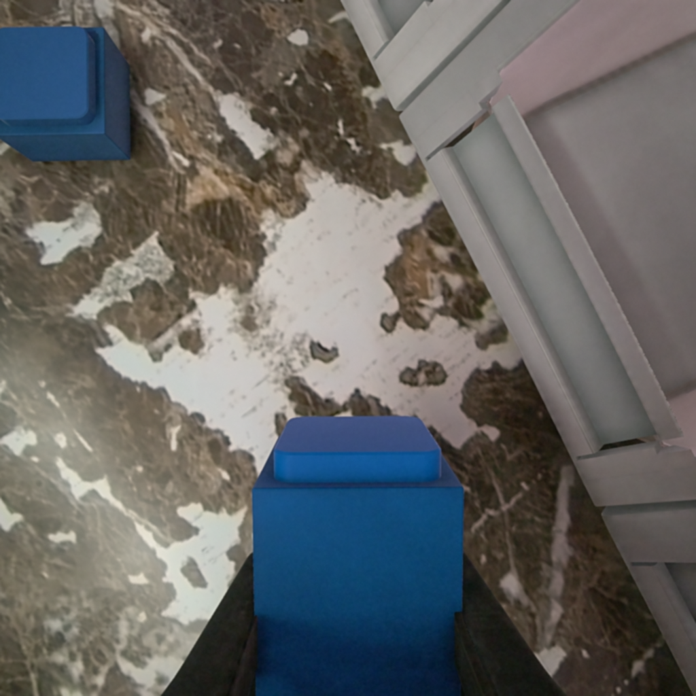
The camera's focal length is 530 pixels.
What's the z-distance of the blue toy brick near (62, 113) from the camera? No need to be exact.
0.15 m

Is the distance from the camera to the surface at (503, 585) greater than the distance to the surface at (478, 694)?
yes

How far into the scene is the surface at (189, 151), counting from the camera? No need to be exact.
0.17 m

